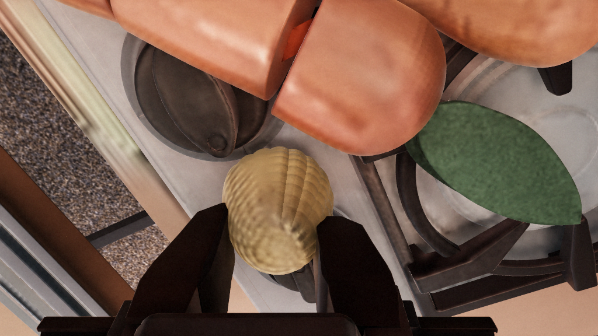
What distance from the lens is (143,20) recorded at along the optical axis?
0.086 meters

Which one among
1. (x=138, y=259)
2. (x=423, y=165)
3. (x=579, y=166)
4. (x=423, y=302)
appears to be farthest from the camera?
(x=138, y=259)

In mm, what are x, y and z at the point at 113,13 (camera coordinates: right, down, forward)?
(-44, -36, 91)

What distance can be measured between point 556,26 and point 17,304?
0.738 feet

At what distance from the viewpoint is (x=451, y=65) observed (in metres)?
0.117

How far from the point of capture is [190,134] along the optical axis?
0.119 metres

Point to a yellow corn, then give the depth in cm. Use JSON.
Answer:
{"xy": [288, 210], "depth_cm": 10.3}

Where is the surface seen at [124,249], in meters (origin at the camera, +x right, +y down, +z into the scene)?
(-0.389, 0.183, 0.865)

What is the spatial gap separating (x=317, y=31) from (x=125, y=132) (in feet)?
0.351

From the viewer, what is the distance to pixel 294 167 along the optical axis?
0.377 ft

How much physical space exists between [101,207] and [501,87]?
0.841m

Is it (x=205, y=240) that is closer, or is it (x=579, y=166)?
(x=205, y=240)

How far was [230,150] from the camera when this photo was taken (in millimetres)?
122

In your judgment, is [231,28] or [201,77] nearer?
[231,28]

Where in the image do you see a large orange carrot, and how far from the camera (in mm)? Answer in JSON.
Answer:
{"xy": [389, 98], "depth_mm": 81}

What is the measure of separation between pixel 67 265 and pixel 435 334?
19.1 cm

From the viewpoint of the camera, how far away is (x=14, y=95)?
69.5cm

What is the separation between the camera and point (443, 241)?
5.91 inches

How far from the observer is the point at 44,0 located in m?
0.121
